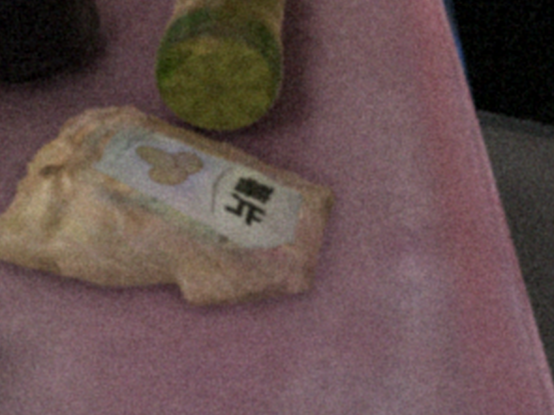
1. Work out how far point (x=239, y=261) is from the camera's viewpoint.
I'd say 328 mm.
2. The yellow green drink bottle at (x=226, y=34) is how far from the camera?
352 mm.
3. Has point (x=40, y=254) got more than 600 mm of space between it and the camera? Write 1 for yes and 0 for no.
0
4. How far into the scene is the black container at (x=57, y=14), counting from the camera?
392 mm or so.
